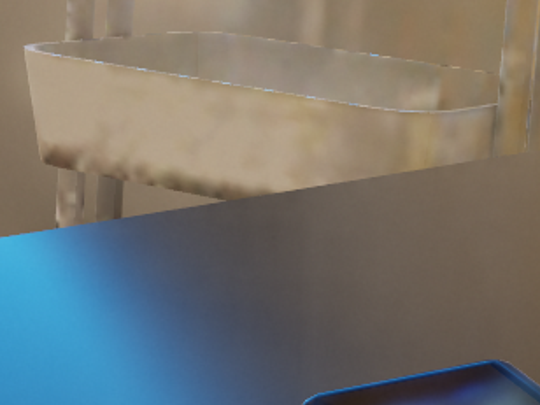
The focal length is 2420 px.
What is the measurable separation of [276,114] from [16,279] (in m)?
1.118

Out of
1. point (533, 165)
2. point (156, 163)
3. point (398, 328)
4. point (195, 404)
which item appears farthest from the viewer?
point (156, 163)

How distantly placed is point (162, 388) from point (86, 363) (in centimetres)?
2.2

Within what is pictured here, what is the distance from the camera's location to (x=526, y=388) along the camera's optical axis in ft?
1.267

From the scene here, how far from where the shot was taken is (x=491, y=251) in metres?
0.640

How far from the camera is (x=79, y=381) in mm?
480

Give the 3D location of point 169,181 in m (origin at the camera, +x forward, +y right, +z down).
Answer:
(1.751, -0.073, -0.015)

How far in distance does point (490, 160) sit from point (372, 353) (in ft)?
0.918

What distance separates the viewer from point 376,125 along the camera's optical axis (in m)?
1.635

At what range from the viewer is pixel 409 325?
1.799ft

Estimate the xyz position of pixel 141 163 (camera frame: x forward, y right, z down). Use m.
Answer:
(1.763, -0.094, -0.028)

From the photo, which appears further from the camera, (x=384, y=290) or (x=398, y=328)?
(x=384, y=290)

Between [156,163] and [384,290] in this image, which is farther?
[156,163]

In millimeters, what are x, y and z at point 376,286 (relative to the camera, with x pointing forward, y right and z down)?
(587, 26, 20)

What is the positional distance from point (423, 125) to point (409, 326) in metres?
1.090

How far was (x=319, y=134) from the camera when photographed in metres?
1.663

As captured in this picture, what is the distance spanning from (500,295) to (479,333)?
0.143ft

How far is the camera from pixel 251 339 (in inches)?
20.66

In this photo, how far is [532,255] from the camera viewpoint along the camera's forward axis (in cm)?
63.9

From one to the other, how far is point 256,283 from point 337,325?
4.3cm

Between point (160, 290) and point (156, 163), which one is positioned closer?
point (160, 290)

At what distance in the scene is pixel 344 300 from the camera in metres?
0.569

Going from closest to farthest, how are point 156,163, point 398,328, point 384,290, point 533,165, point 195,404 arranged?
1. point 195,404
2. point 398,328
3. point 384,290
4. point 533,165
5. point 156,163
